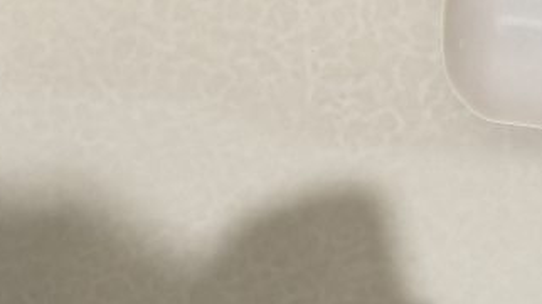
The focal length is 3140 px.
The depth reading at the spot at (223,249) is 1.34 m.
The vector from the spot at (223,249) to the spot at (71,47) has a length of 0.12 m.
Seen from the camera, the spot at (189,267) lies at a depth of 1.34 m.
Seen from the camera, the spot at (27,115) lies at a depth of 1.39 m.
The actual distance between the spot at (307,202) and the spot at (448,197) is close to 0.06 m.
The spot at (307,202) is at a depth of 1.34 m.
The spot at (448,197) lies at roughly 1.33 m from the camera.
